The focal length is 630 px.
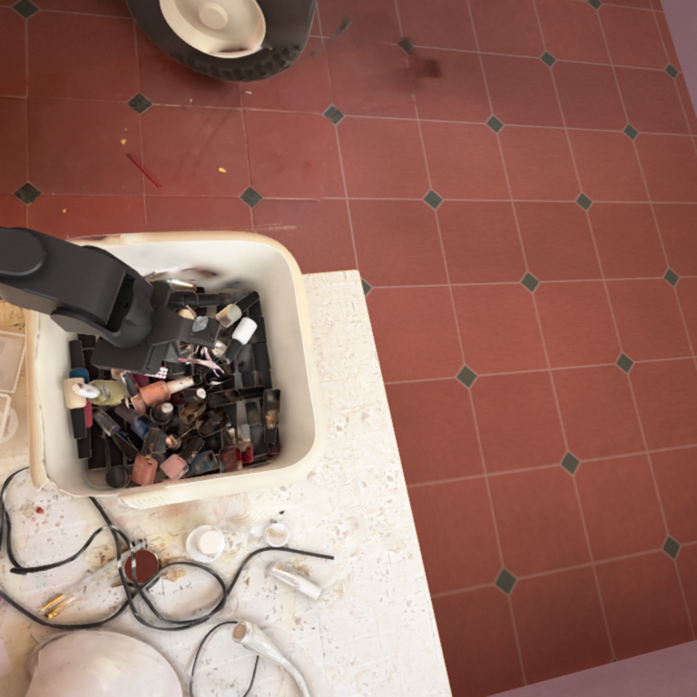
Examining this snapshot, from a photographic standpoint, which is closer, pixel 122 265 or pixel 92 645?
pixel 122 265

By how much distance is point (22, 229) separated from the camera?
565mm

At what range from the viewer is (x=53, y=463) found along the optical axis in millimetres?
716

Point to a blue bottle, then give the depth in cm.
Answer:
[142,421], 81.9 cm

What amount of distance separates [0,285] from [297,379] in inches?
14.97

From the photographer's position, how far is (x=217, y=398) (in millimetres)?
845

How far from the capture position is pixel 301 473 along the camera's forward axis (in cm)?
77.5

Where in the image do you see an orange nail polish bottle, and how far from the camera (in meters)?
(160, 389), 0.829 meters

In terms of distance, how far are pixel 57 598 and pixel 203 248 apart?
1.547 ft

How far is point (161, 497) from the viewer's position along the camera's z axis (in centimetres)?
71.7

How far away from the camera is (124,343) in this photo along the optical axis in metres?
0.65

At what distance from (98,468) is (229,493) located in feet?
0.64

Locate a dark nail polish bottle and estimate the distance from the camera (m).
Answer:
(230, 398), 0.855 m

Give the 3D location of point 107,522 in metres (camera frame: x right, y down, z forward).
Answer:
(-0.309, 0.223, 0.803)

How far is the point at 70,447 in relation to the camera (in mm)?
788

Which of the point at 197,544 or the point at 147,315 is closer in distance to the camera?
the point at 147,315

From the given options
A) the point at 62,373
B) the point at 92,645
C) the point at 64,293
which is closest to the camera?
the point at 64,293

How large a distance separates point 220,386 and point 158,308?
9.72 inches

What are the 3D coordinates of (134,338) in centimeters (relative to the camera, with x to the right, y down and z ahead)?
(-22.1, -1.0, 65.0)

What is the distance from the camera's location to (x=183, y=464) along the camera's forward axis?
0.82m
